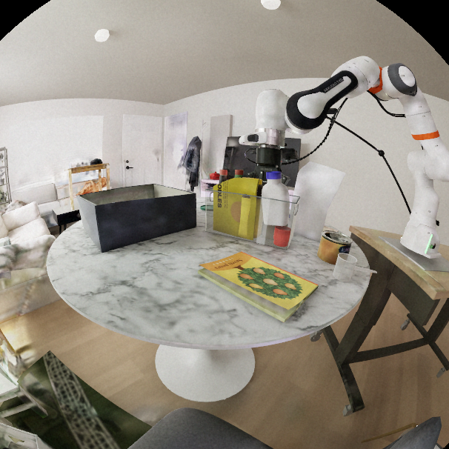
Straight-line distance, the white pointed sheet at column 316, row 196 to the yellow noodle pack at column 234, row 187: 25.9 cm.
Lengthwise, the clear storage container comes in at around 25.4 cm.
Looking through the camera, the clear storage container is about 51.9 cm away.
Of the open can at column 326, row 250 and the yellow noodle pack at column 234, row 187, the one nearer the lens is the open can.
